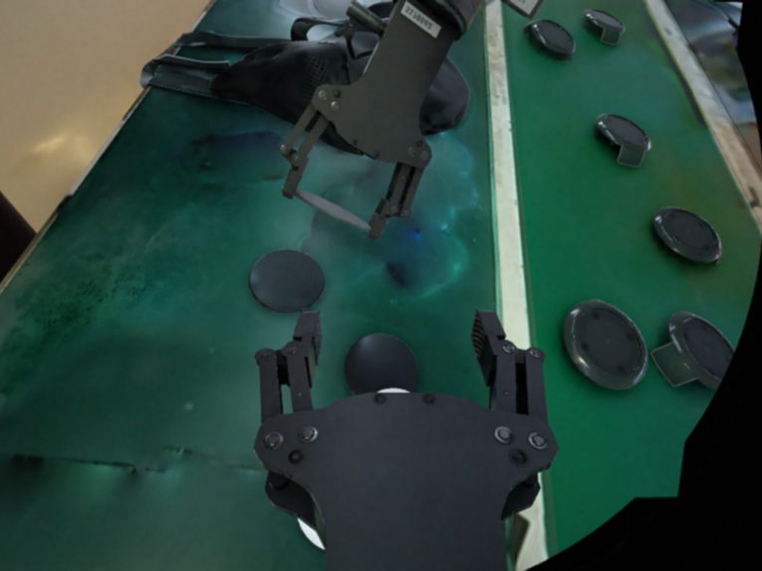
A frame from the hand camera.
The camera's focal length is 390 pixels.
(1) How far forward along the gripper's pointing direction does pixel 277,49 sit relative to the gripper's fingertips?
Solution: roughly 354 millimetres
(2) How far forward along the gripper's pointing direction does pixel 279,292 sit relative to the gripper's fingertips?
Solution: roughly 133 millimetres
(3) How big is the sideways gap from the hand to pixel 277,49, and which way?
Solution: 117 millimetres to the left
